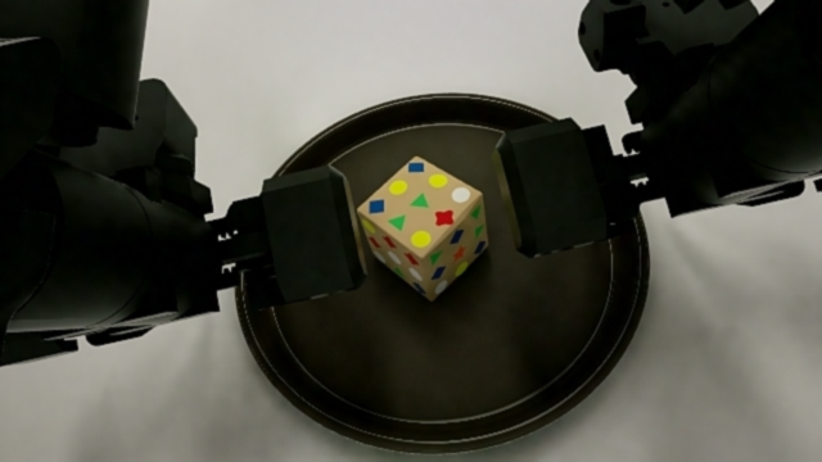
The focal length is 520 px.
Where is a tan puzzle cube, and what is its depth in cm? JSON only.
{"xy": [427, 244], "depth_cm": 29.7}
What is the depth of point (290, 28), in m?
0.526
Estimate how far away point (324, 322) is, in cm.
34.2
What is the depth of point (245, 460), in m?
0.304
